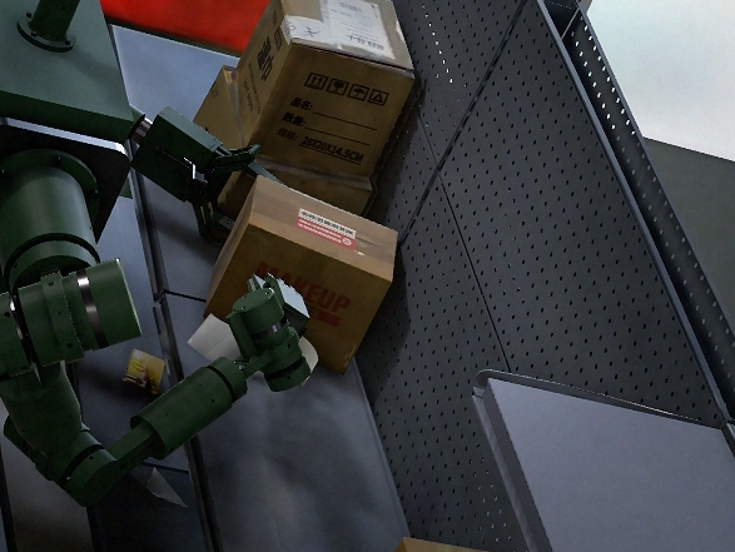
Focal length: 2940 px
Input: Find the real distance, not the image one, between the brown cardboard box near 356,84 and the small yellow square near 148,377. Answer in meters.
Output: 0.59 meters
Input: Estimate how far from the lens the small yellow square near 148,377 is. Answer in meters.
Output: 4.33 meters
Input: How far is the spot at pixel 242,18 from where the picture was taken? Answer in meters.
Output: 5.26 meters
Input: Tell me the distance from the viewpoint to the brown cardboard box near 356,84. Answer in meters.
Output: 4.03 meters
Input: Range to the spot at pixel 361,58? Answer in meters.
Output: 4.01 meters
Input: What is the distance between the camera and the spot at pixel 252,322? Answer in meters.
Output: 3.52 meters
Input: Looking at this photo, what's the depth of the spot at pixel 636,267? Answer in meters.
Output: 3.38 meters
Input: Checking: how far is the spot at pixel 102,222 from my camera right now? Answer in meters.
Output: 3.36 meters
